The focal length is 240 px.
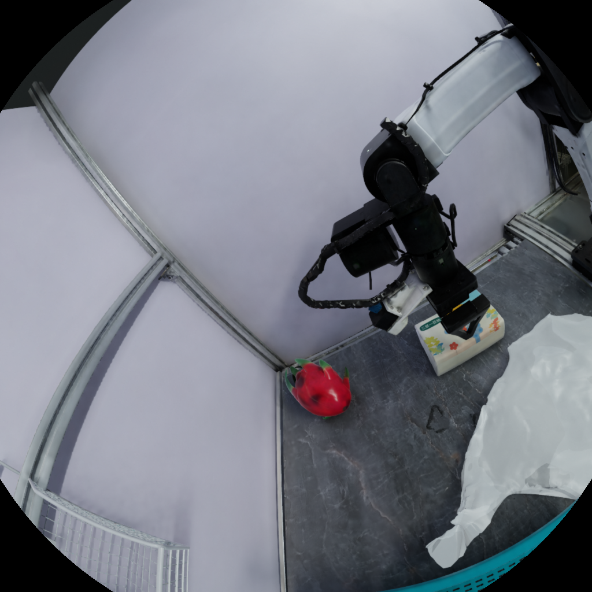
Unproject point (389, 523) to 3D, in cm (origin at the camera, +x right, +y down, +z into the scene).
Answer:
(13.5, 32.6, 21.4)

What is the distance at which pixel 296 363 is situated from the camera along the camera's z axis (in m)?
0.598

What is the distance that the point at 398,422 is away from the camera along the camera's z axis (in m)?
0.333

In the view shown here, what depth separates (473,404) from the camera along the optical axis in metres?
0.272

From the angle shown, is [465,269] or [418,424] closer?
[465,269]

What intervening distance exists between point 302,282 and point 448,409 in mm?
303

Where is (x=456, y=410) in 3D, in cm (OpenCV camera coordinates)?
(24.9, 17.8, 28.4)

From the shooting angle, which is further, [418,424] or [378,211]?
[418,424]

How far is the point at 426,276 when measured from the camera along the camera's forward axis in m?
0.263

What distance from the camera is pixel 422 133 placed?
0.154 meters

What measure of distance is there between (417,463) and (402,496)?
0.181 feet

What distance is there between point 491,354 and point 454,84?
0.389 m

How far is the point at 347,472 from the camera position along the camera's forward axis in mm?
316

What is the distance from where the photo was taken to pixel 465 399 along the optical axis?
0.938 ft

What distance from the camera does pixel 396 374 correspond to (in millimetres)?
400

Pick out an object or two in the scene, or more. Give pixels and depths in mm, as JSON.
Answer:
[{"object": "red dragon fruit", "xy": [317, 389], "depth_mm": 386}]

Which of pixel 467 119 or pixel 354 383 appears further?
pixel 354 383

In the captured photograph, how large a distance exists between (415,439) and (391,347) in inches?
7.80
